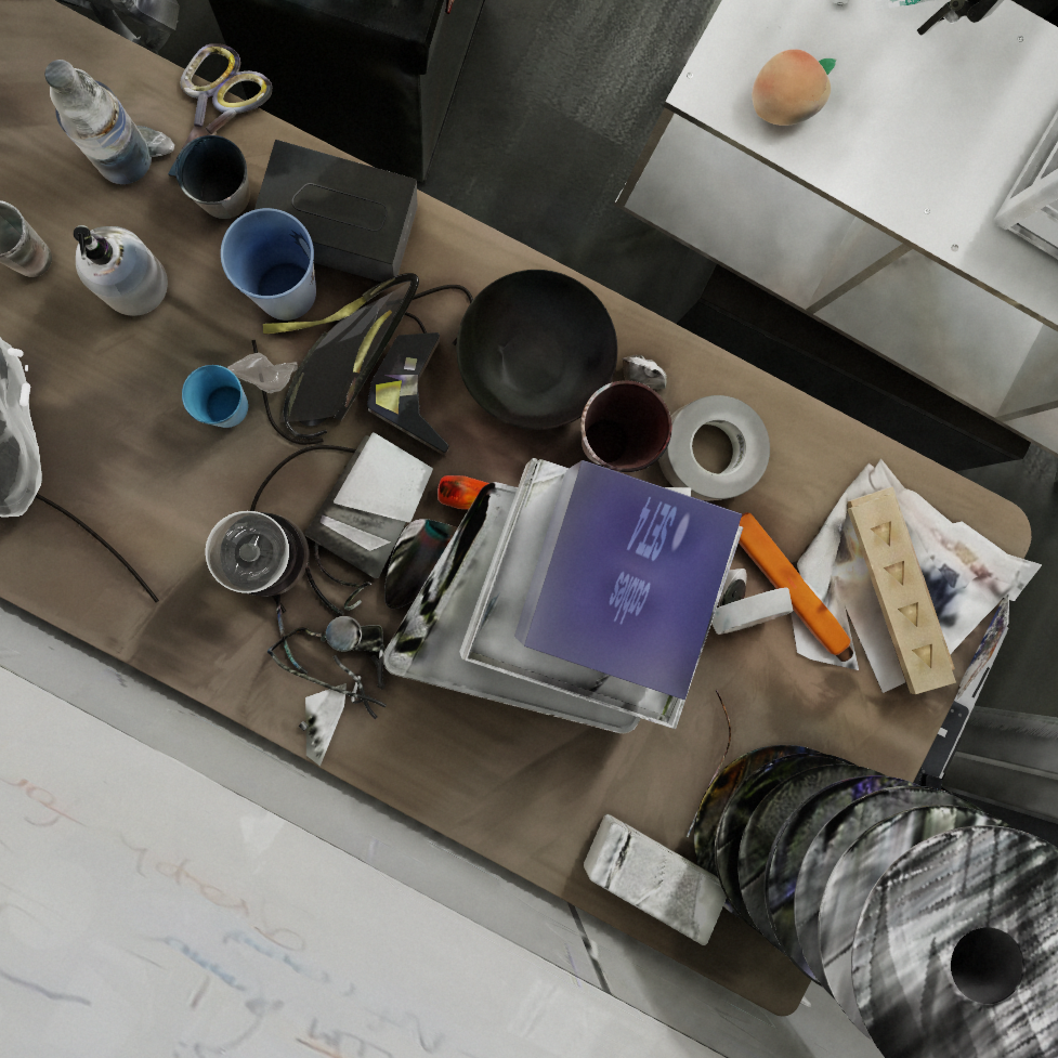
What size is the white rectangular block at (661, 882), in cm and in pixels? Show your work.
Real size ≈ 15.1 cm
Edge pixels: (592, 842), (718, 916)
Apparent size = √((718 - 592)² + (916 - 842)²) = 146 px
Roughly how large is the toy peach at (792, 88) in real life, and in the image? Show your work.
Real size ≈ 7.7 cm
Edge pixels: (755, 79), (828, 97)
Apparent size = √((828 - 755)² + (97 - 79)²) = 75 px
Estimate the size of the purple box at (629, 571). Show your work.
Real size ≈ 17.3 cm
Edge pixels: (598, 671), (657, 485)
Apparent size = √((657 - 598)² + (671 - 485)²) = 195 px
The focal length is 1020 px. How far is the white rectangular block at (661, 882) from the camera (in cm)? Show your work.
Distance from the camera = focal length · real size / apparent size = 1020 · 15.1 / 146 = 105.5 cm
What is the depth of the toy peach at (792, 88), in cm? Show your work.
Distance from the camera = focal length · real size / apparent size = 1020 · 7.7 / 75 = 104.7 cm
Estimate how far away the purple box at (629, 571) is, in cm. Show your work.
Distance from the camera = focal length · real size / apparent size = 1020 · 17.3 / 195 = 90.5 cm
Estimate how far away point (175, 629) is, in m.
1.137
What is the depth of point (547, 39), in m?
1.976
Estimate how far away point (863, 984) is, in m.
0.739
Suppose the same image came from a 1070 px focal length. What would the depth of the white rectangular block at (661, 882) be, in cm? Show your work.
Distance from the camera = focal length · real size / apparent size = 1070 · 15.1 / 146 = 110.7 cm
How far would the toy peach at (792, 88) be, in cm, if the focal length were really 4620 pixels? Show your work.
Distance from the camera = focal length · real size / apparent size = 4620 · 7.7 / 75 = 474.3 cm
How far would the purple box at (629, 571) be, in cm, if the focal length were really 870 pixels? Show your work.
Distance from the camera = focal length · real size / apparent size = 870 · 17.3 / 195 = 77.2 cm
